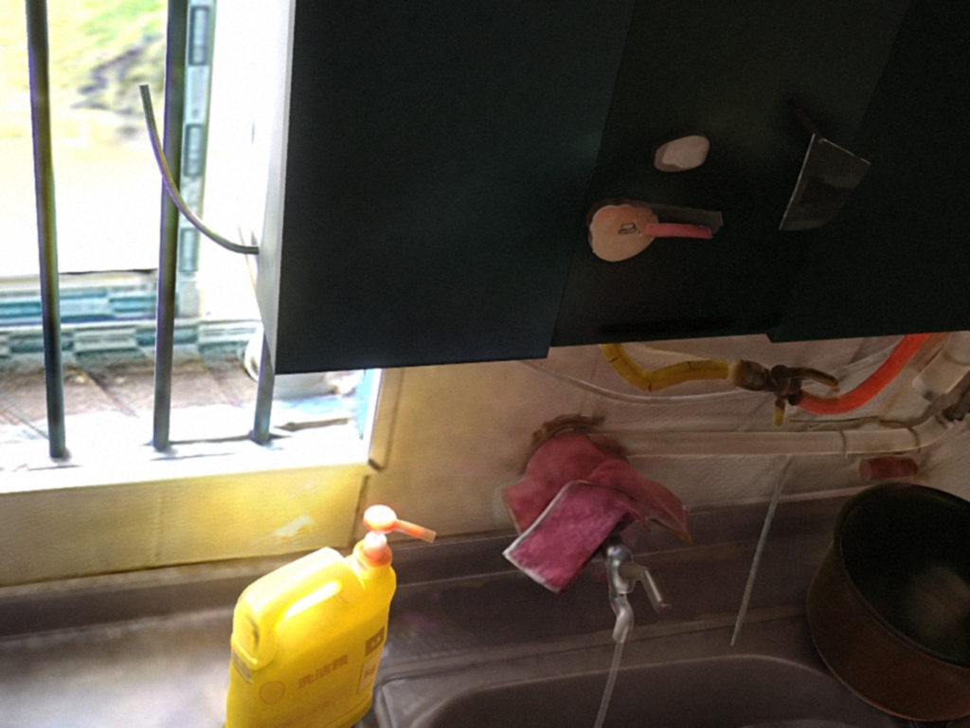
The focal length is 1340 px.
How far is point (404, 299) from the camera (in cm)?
85.1
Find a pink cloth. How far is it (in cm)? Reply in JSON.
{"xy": [563, 523], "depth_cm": 119.3}
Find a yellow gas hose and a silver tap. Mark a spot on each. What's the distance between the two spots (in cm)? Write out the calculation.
Yellow gas hose: pixel (714, 373), depth ≈ 117.7 cm
Silver tap: pixel (618, 553), depth ≈ 118.1 cm
Gap in the image plane ≈ 18.0 cm
Depth gap = 118.1 - 117.7 = 0.4 cm
Distance = √(gap in the image plane² + depth gap²) = √(18.0² + 0.4²) = 18.0 cm
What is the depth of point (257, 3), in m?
0.839
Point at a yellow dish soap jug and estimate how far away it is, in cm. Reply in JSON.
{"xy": [322, 611], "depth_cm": 111.5}
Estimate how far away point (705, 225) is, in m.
0.824
